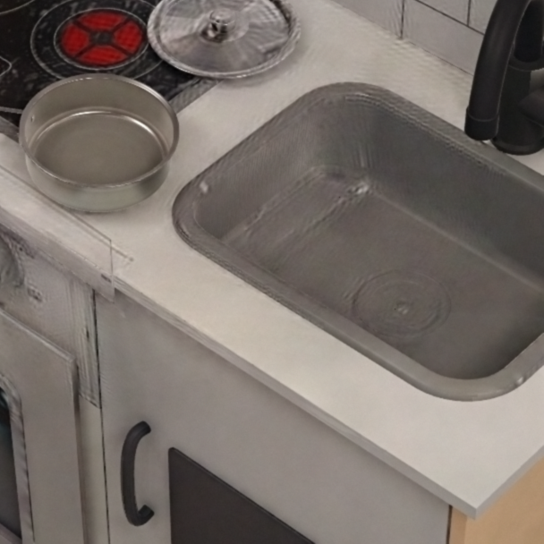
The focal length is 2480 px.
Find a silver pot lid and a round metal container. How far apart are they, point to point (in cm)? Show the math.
Silver pot lid: pixel (266, 31), depth ≈ 158.2 cm
Round metal container: pixel (68, 126), depth ≈ 152.4 cm
Difference in the image plane ≈ 14.1 cm
Depth difference = 158.2 - 152.4 = 5.8 cm
Distance = √(difference in the image plane² + depth difference²) = √(14.1² + 5.8²) = 15.2 cm
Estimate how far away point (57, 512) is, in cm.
167.2
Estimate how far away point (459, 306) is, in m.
1.501
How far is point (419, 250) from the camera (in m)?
1.537
